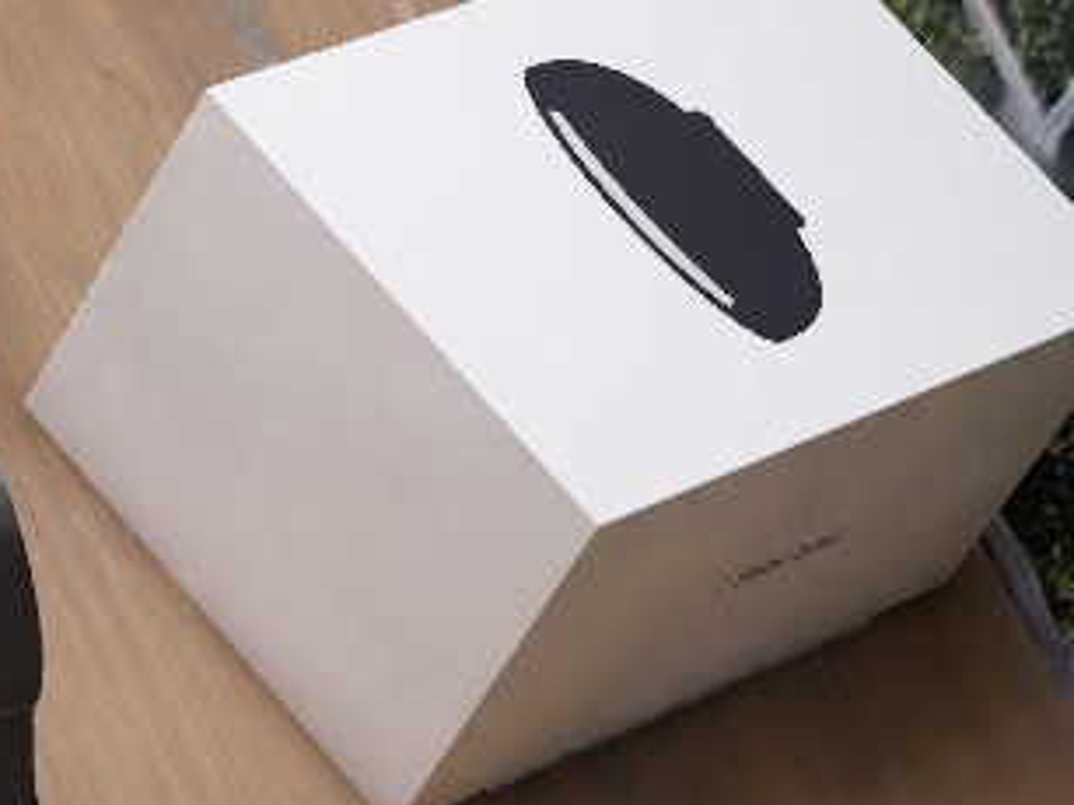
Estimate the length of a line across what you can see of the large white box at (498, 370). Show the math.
True size ≈ 44.1 cm
Edge pixels: (136, 534), (1010, 139)
Size in pixels = √((1010 - 136)² + (534 - 139)²) = 959 px
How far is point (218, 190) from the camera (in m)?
2.866
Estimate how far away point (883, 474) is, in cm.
297.1
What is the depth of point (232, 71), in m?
3.207
